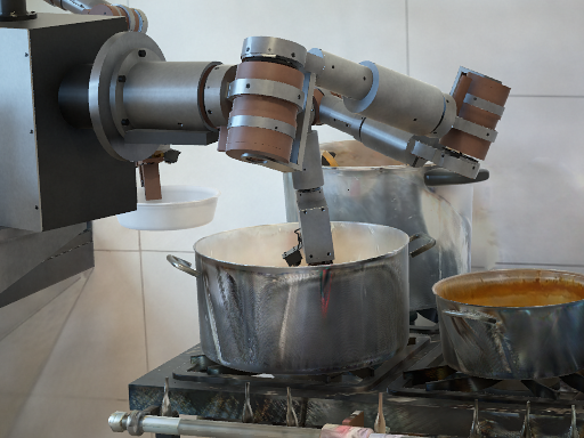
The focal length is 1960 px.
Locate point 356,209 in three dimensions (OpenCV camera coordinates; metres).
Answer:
(0.107, -0.016, 3.266)

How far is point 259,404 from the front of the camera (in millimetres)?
2947

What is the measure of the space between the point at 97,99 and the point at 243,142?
8.54 inches

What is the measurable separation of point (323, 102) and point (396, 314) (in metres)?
0.344

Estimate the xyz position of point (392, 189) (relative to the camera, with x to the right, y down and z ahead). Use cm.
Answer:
(16.7, -4.8, 325.3)

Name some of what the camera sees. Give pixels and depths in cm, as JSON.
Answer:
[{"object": "black metal stove", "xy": [426, 368], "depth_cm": 297.2}, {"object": "white bowl", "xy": [183, 205], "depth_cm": 309.7}]

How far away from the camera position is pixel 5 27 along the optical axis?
2.643 metres

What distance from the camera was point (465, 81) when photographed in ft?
8.991

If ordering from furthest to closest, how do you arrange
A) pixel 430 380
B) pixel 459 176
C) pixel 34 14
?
pixel 459 176, pixel 430 380, pixel 34 14

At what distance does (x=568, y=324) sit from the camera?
286.8cm

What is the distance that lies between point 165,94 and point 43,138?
0.195m

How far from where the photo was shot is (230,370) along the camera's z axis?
3041 millimetres

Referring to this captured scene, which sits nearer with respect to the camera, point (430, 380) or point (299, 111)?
point (299, 111)

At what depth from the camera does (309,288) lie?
2913mm

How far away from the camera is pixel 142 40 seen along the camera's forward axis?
104.57 inches

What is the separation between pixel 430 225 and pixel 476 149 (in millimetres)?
551

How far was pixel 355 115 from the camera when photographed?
2.910m

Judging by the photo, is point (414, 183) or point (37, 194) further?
point (414, 183)
